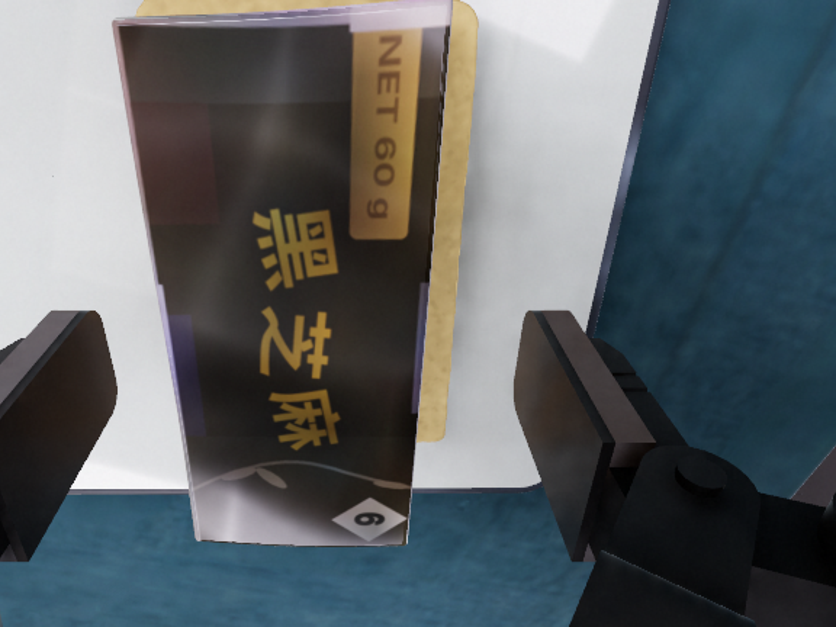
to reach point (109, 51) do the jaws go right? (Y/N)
N
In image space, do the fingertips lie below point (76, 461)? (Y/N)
N
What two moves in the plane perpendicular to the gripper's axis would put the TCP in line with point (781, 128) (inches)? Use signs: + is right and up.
(4.7, 1.0)
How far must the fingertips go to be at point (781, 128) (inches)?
5.5
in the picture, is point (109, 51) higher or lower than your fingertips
higher
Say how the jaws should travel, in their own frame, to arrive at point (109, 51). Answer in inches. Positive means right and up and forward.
(-2.0, 1.8, 2.3)
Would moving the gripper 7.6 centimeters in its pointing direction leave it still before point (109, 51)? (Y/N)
N
